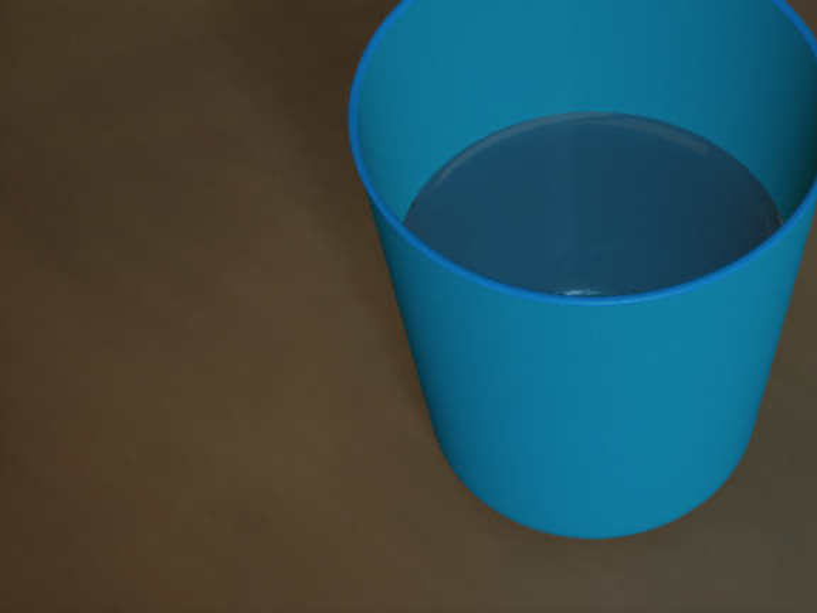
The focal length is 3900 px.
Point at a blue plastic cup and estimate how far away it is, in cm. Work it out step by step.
Pixel: (531, 180)
Endpoints: (388, 269), (798, 269)
Apparent span = 798 − 388 = 410 px
Physical span ≈ 6.4 cm
Depth = focal length × physical span / apparent span = 3900 × 6.4 / 410 = 60.9 cm
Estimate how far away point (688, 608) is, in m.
0.654
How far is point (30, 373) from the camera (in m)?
0.686
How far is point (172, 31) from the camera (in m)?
0.735
